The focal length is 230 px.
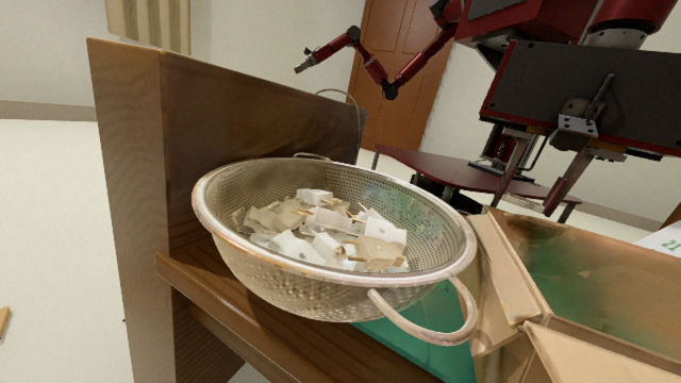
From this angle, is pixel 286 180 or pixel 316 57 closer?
pixel 286 180

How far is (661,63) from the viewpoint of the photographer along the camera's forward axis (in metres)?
0.187

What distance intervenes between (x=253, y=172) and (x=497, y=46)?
0.925 metres

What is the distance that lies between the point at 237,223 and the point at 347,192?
0.523 feet

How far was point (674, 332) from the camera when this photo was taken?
194 millimetres

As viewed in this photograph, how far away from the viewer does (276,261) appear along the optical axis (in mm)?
114

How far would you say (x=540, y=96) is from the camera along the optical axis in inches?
9.03

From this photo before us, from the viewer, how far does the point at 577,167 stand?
231 millimetres

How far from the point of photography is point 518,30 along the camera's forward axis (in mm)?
662

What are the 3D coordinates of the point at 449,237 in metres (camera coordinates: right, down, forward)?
(0.106, 0.045, 0.225)

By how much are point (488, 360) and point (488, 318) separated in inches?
1.63

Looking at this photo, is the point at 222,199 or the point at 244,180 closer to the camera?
the point at 222,199

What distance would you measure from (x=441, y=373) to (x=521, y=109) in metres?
0.256

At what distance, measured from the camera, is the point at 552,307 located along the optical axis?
0.229m

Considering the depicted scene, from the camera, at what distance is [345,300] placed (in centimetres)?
13.3

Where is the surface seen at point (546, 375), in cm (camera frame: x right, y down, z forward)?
(9.2, 8.2, 10.3)

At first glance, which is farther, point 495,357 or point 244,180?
point 244,180
